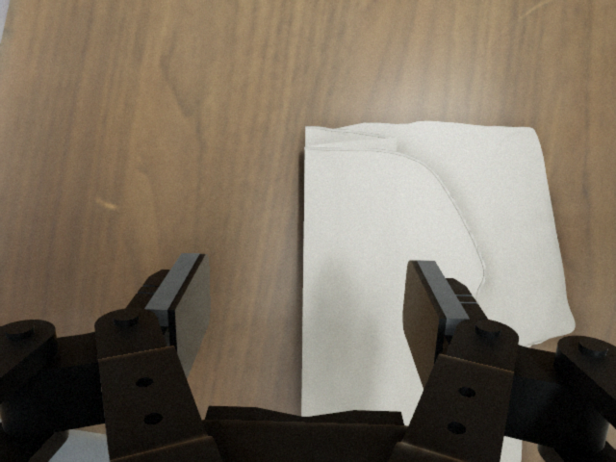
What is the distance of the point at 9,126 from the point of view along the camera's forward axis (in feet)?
0.741

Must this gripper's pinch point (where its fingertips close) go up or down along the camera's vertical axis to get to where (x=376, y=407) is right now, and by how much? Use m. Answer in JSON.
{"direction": "down", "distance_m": 0.051}

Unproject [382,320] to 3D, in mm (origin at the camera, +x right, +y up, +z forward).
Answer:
(29, -35, 214)

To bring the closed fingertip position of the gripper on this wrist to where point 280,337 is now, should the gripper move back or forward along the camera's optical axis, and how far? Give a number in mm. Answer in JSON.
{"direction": "forward", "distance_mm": 72}

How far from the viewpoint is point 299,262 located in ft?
0.747

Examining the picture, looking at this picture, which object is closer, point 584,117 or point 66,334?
point 66,334

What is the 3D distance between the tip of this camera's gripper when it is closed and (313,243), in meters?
0.067

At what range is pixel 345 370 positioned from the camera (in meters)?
0.214

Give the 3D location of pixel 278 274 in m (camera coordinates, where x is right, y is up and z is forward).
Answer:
(-0.012, -0.018, 0.227)

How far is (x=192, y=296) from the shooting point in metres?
0.133

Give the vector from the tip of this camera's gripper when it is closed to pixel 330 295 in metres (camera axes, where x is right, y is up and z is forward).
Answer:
(0.009, -0.008, 0.064)

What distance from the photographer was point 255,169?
0.755 ft

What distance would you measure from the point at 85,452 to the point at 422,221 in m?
0.163

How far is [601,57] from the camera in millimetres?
244

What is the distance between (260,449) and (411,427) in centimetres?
2.1

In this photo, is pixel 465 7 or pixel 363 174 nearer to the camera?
pixel 363 174

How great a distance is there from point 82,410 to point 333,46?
18.3 cm

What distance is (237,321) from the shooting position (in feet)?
0.735

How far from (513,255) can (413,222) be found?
0.048 metres

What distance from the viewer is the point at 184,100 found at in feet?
0.758

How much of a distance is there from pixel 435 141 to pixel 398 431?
0.170 meters

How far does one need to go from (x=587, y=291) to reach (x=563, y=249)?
0.020 metres

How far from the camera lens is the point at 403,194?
0.219m

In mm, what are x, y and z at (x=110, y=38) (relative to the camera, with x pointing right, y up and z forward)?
(-84, 82, 232)

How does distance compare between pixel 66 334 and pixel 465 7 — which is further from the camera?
pixel 465 7
